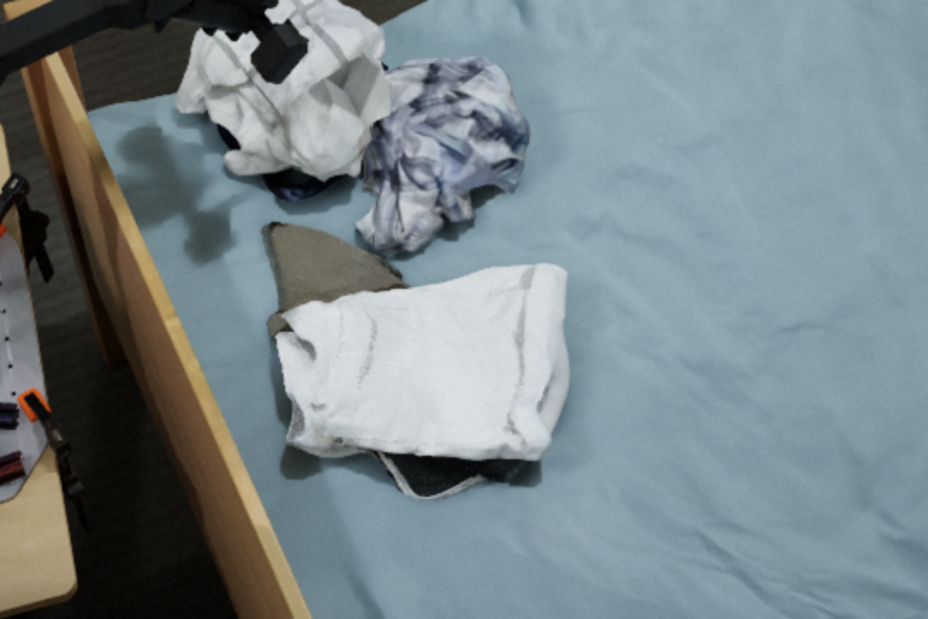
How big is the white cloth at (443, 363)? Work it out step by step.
Real size ≈ 34.8 cm
Endpoints: (283, 367), (568, 361)
Apparent size = sqrt((568 - 283)^2 + (367 - 361)^2) = 285 px
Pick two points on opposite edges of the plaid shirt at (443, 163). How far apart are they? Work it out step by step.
Real size ≈ 23.5 cm
Endpoints: (435, 233), (457, 60)
Apparent size = sqrt((457 - 435)^2 + (233 - 60)^2) = 174 px
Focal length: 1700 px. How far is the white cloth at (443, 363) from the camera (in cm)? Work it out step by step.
Depth = focal length * real size / apparent size = 1700 * 34.8 / 285 = 207.6 cm
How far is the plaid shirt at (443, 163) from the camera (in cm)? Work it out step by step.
Depth = focal length * real size / apparent size = 1700 * 23.5 / 174 = 229.6 cm
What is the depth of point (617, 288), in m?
2.232
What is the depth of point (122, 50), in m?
3.352
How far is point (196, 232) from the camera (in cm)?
220.7
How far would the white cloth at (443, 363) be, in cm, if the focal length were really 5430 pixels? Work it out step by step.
Depth = focal length * real size / apparent size = 5430 * 34.8 / 285 = 663.0 cm
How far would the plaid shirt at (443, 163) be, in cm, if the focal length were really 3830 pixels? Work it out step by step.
Depth = focal length * real size / apparent size = 3830 * 23.5 / 174 = 517.3 cm
